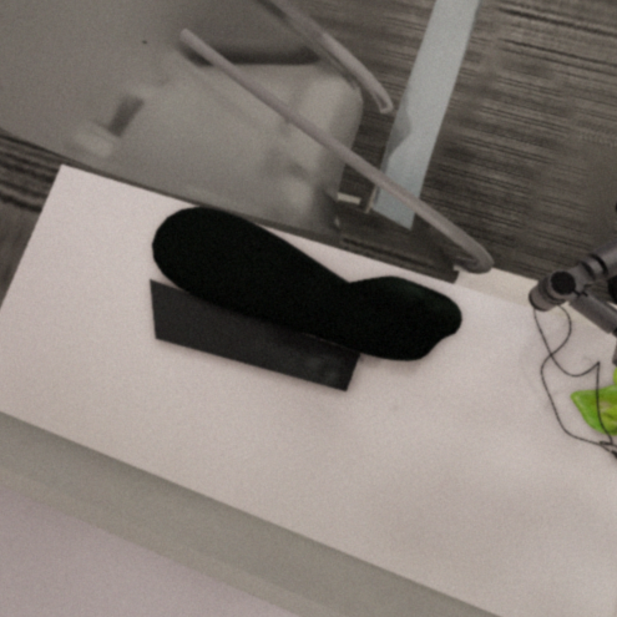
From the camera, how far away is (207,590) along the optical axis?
4.022ft

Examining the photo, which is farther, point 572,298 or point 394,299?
point 394,299

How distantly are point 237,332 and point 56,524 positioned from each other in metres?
0.59

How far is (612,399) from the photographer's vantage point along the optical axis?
3.806 ft

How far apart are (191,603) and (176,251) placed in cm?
76.4

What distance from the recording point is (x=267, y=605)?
120.7cm

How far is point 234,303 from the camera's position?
4.141 feet

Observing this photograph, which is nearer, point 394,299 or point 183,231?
point 394,299

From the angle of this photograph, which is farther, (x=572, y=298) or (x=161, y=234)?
(x=161, y=234)

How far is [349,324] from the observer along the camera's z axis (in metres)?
1.22

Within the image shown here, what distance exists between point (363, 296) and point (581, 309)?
0.43 meters

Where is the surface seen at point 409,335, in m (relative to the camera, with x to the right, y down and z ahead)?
(0.216, 0.057, 1.207)

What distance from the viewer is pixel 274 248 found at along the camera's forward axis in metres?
1.26

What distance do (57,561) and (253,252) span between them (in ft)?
2.65

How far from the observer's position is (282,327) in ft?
4.15

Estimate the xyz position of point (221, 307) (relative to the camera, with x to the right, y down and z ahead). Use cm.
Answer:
(-20.0, -0.4, 128.4)

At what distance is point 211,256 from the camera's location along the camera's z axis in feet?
4.20
